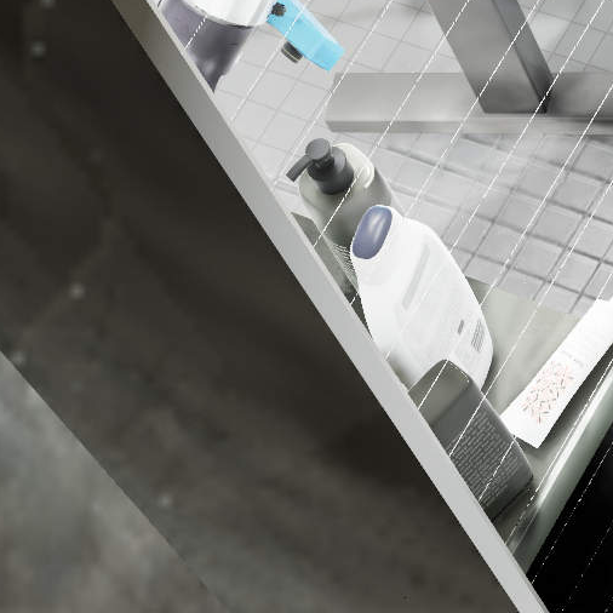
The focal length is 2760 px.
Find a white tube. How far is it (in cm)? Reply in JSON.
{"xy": [560, 390], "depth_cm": 214.7}
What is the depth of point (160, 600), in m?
2.62
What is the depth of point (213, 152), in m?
1.57
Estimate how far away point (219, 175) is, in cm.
160.1
